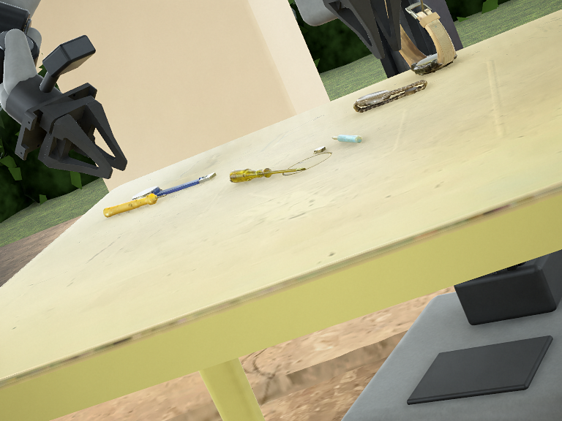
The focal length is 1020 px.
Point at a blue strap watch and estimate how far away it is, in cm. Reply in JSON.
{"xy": [157, 188], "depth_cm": 115.7}
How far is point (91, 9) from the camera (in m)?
2.65
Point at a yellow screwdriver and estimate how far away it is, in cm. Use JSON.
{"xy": [241, 175], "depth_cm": 101.0}
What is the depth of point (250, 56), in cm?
262.0
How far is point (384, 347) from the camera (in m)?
2.25
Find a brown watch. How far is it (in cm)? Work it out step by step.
Pixel: (370, 101)
Endpoints: (353, 107), (426, 80)
Size in pixels = √((426 - 353)² + (107 - 80)²) = 78 px
Actual size ≈ 8.4 cm
Distance from the camera = focal length · actual size / size in pixels = 1020 · 8.4 / 78 = 109.8 cm
